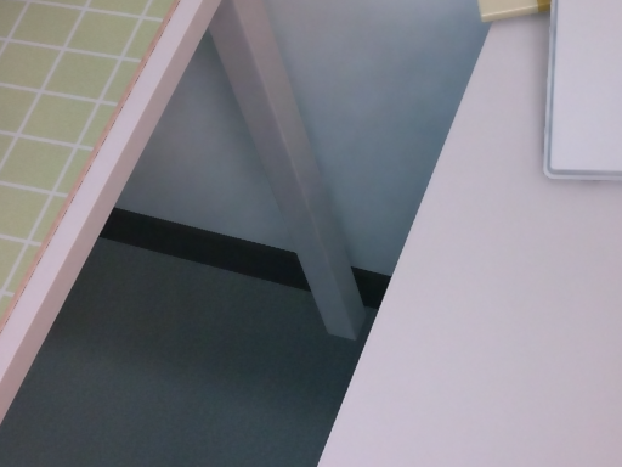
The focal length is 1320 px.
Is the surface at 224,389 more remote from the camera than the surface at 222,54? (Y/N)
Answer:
Y
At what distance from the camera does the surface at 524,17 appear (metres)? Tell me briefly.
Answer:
The camera is 0.89m from the surface at 524,17.
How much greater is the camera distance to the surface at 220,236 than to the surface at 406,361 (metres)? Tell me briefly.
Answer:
About 0.90m.
